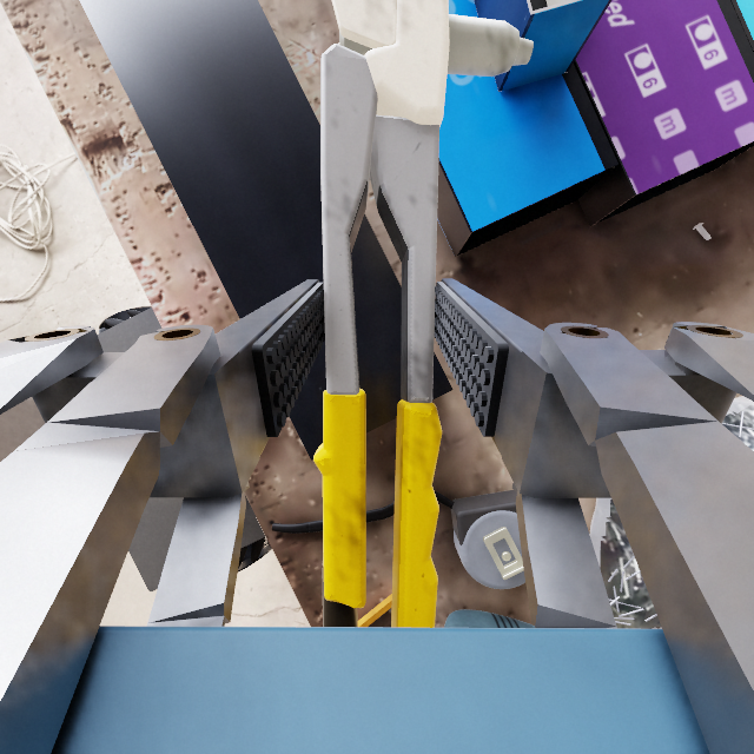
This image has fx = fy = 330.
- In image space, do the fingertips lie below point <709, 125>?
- yes
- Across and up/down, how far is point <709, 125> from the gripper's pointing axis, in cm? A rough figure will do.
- right 19 cm and up 8 cm
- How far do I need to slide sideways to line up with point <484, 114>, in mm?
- right 61 mm
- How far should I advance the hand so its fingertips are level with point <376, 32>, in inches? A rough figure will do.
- 1 in
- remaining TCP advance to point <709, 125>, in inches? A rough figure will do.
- 4 in
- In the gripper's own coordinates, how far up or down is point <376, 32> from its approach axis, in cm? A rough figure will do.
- up 9 cm
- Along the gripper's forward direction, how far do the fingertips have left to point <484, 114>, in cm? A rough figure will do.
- 11 cm
